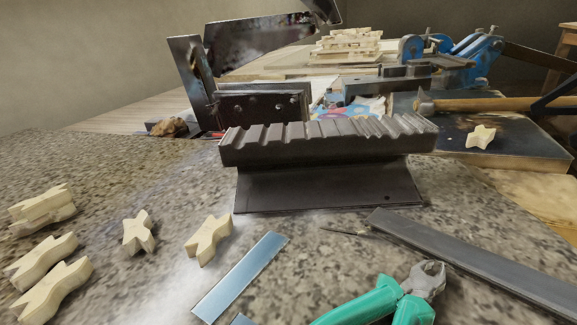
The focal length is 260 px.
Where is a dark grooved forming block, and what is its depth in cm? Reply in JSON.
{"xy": [363, 152], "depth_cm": 29.8}
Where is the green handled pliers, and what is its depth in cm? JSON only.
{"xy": [407, 299], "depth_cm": 17.9}
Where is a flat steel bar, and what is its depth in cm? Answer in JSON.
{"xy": [453, 249], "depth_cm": 22.2}
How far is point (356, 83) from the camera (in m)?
0.680
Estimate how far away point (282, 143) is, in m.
0.294
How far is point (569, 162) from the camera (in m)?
0.333
